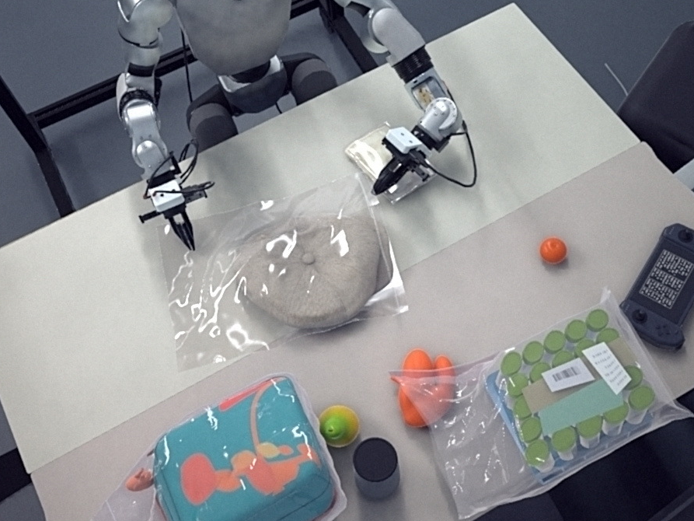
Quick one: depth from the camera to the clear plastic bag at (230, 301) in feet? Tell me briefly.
Somewhere near 4.6 ft.

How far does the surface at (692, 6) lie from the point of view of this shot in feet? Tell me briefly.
It's about 8.6 ft away.

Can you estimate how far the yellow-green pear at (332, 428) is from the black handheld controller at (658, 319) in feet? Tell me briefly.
Around 1.8 ft.

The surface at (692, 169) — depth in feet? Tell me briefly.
The depth is 5.5 ft.

